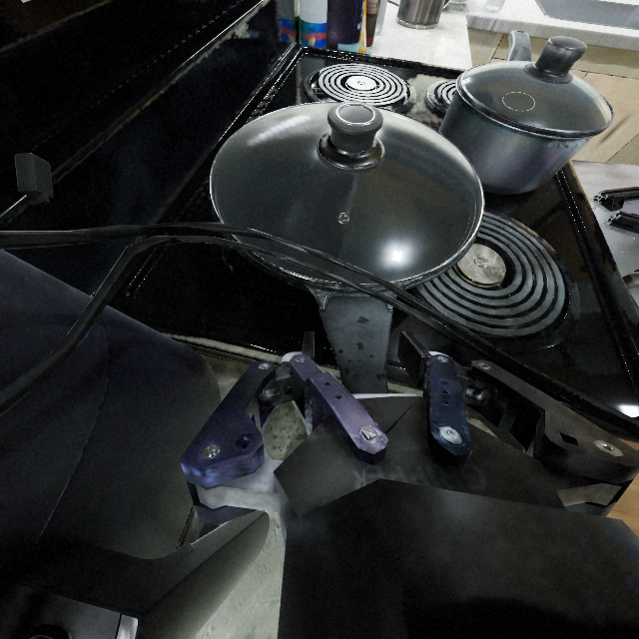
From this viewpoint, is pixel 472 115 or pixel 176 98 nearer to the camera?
pixel 176 98

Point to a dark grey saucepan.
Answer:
[520, 163]

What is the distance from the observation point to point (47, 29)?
0.147 metres

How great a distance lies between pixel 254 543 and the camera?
0.510ft

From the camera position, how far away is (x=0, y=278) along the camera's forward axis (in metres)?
0.079

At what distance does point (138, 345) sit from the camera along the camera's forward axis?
13.5 centimetres

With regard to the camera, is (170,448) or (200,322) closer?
(170,448)

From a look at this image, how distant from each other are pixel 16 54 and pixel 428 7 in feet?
3.952

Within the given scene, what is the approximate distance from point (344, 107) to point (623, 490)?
26.6 centimetres

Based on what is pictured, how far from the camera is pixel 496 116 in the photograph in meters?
0.264

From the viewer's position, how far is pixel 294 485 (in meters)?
0.062

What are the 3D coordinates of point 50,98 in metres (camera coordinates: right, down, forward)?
(-0.194, -0.160, 0.161)

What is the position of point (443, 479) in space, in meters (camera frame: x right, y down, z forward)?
(0.036, 0.046, 0.064)

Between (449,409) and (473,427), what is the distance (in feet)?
0.040

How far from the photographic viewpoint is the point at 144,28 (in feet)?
0.682

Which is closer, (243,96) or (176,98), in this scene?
(176,98)

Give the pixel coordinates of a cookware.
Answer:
(540, 97)

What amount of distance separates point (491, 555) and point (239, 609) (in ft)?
0.871

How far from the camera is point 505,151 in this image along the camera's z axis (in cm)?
28.2
